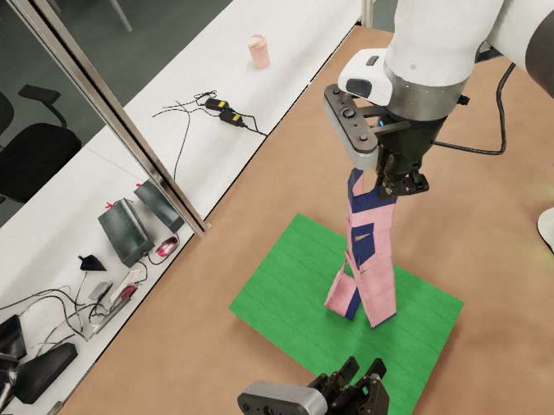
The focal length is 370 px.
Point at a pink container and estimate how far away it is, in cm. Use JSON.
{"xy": [255, 47], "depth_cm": 161.4}
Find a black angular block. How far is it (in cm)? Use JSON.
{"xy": [34, 384], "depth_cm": 109.2}
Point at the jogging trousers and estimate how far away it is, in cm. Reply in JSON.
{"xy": [342, 289], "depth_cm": 100.1}
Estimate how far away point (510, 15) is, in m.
0.332
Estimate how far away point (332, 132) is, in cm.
142.8
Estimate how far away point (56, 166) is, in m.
1.978
